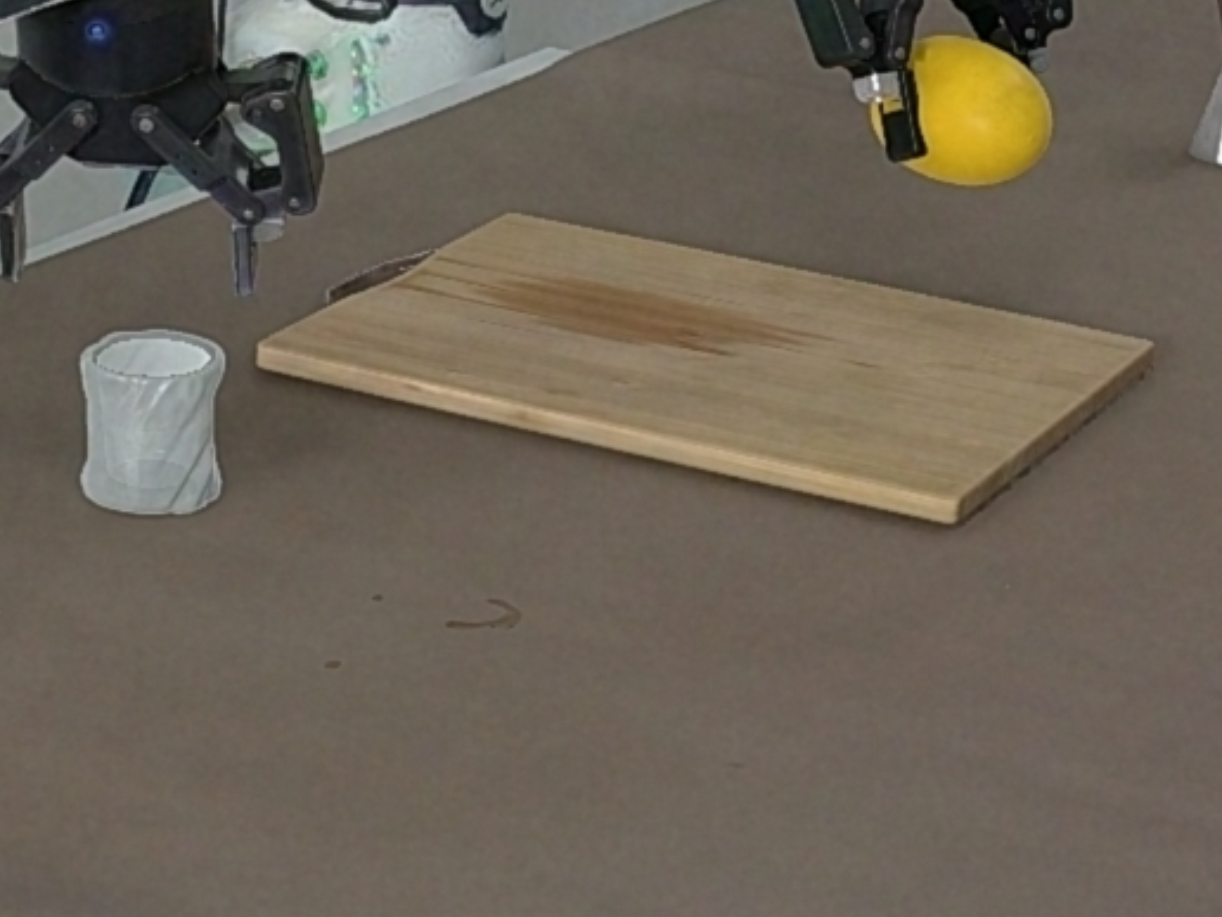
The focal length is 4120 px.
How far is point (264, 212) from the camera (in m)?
1.578
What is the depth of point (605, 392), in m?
1.767
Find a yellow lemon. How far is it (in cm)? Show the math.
Position in the image: (976, 138)
Edge pixels: (975, 184), (979, 40)
Span in the image = sqrt((979 - 975)^2 + (184 - 40)^2) = 144 px
Actual span: about 6.3 cm
Distance from the camera = focal length * actual span / span in the image = 4120 * 6.3 / 144 = 180.2 cm
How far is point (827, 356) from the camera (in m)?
1.821
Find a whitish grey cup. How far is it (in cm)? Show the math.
Position in the image: (133, 389)
Edge pixels: (88, 421), (212, 421)
Span in the image = 212 - 88 = 124 px
Actual span: about 5.0 cm
Distance from the camera = focal length * actual span / span in the image = 4120 * 5.0 / 124 = 166.1 cm
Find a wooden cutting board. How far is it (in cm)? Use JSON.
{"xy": [796, 366], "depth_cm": 180.7}
